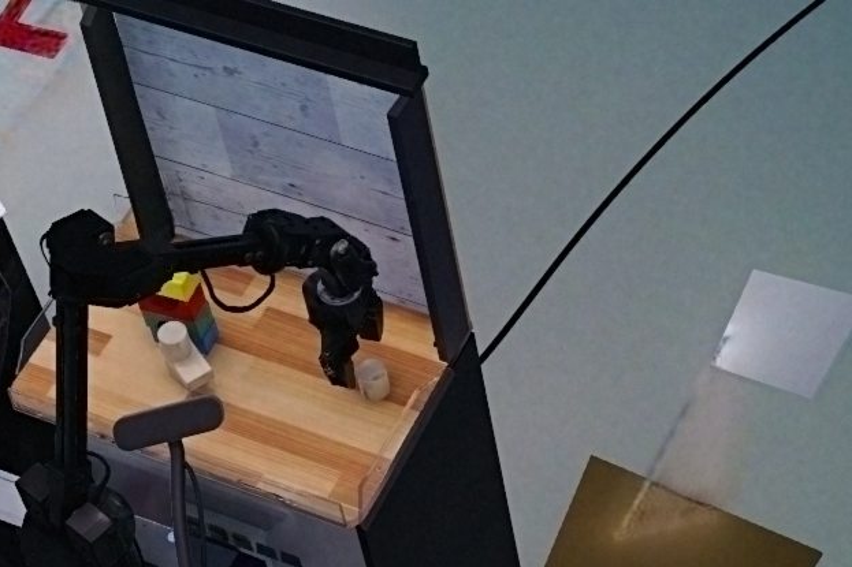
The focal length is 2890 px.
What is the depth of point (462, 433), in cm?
286.5
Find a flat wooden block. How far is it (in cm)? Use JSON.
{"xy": [186, 372], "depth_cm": 276.5}
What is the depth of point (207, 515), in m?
2.836
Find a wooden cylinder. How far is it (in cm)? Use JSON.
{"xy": [375, 368], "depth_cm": 275.0}
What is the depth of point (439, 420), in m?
2.800
